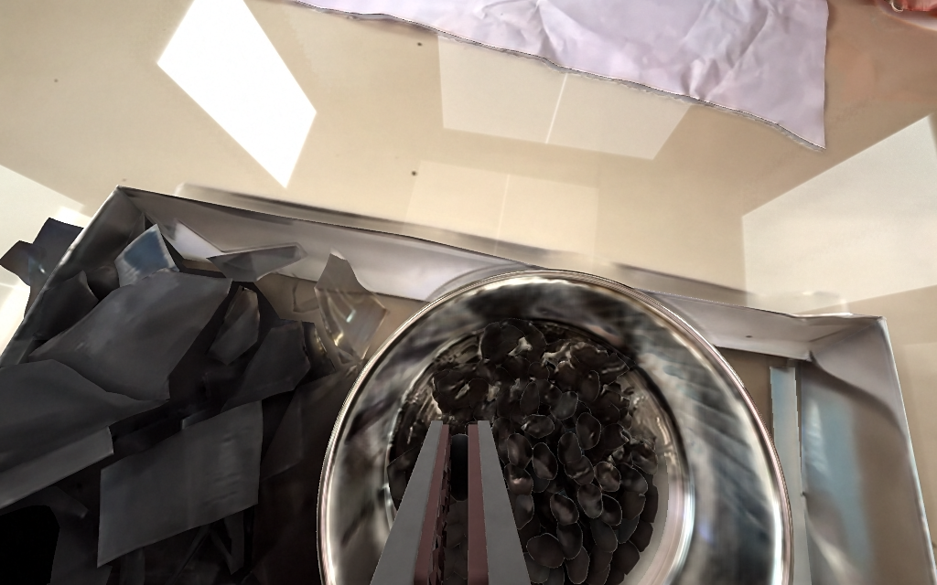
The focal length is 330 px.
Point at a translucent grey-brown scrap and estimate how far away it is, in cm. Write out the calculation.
Location: (341, 290)
Edge pixels: (324, 326), (367, 290)
Apparent span = √((367 − 324)² + (326 − 290)²) = 56 px
Physical span ≈ 3.6 cm
Distance = focal length × physical span ÷ apparent span = 330 × 3.6 ÷ 56 = 21.2 cm
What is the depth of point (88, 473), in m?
0.18
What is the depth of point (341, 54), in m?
0.29
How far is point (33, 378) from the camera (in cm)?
14.4
